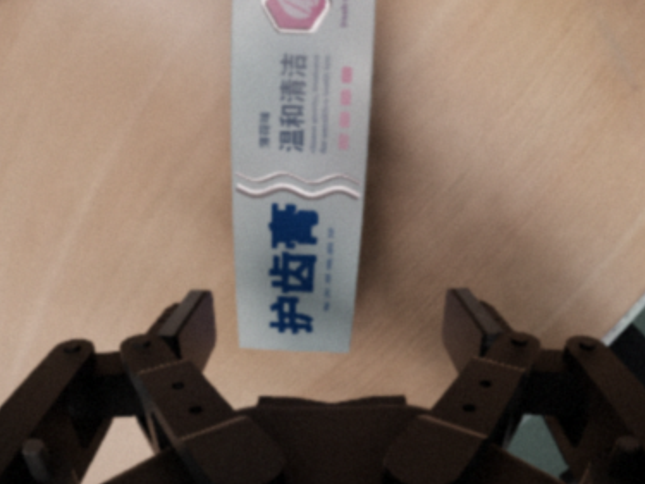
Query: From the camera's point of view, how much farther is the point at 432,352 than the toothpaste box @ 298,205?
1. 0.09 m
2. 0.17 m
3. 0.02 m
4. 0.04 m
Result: 1.
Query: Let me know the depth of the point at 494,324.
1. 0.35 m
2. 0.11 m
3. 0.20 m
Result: 2.
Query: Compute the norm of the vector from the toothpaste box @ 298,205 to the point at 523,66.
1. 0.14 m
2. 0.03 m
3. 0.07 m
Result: 1.
